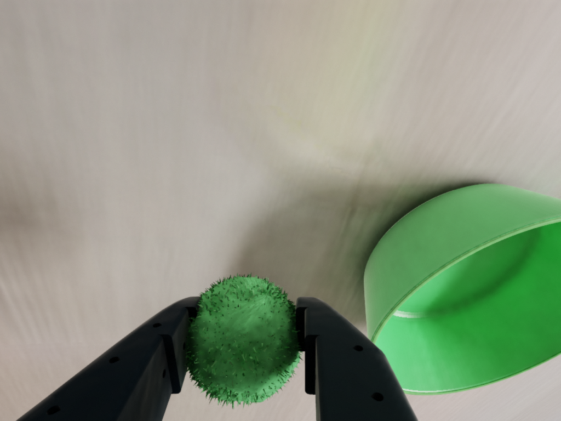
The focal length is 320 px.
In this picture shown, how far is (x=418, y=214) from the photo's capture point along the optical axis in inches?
5.14

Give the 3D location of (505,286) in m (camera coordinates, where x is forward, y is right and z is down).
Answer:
(0.174, 0.124, 0.042)

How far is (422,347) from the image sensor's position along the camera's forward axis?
0.17 m

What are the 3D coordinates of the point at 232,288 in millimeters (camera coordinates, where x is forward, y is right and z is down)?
(70, -11, 17)

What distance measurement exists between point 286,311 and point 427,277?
0.06 metres

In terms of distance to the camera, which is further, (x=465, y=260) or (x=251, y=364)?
(x=465, y=260)

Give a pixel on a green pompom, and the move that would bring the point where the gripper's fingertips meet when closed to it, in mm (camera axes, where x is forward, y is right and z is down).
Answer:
(237, 321), offset (-15, -4, -1)

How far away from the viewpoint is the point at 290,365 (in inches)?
2.65

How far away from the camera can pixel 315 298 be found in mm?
73

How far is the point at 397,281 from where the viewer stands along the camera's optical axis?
0.12m

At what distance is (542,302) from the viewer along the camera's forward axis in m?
0.16

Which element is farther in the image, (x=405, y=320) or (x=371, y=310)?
(x=405, y=320)

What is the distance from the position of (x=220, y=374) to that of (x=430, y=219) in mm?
97

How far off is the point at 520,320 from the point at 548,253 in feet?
0.13

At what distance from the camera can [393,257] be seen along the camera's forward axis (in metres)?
0.12

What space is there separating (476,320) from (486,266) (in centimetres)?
3.4

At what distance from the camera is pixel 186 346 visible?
0.219 feet

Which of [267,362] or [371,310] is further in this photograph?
[371,310]
